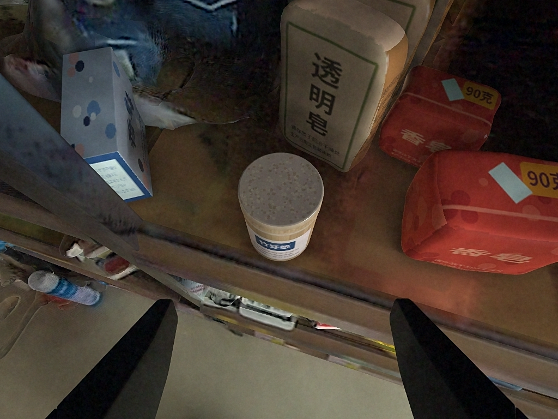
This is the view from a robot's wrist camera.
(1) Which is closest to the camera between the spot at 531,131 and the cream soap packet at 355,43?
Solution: cream soap packet at 355,43
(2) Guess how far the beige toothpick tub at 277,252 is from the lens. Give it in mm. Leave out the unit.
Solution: 208
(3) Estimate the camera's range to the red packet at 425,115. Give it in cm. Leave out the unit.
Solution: 21
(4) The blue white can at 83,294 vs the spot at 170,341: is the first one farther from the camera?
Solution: yep
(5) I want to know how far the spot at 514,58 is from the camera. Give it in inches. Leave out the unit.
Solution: 9
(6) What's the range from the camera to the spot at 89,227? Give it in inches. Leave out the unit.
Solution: 9
